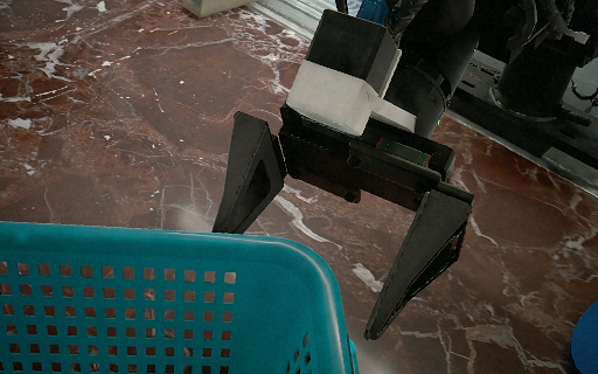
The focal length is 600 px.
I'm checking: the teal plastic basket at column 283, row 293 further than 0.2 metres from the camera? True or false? true
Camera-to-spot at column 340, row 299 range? 0.297 metres
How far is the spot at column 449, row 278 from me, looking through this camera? 0.455 metres
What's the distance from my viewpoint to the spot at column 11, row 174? 0.485 metres
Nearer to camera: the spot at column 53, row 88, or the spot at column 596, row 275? the spot at column 596, row 275
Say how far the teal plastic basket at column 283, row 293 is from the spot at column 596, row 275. 0.287 metres
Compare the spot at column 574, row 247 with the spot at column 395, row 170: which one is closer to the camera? the spot at column 395, row 170
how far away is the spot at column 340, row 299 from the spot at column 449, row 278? 0.183 metres
